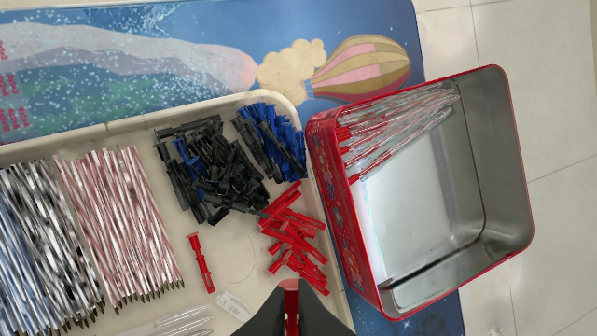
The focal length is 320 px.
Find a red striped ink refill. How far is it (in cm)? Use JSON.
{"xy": [66, 183], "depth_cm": 23.1}
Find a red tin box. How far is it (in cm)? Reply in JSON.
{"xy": [415, 212], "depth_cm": 34.3}
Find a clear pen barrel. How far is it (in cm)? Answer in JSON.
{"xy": [173, 321], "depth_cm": 25.6}
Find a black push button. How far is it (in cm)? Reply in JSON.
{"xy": [163, 150], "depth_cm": 24.8}
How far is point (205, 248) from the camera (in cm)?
27.1
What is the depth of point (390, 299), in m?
0.303
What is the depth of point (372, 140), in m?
0.320
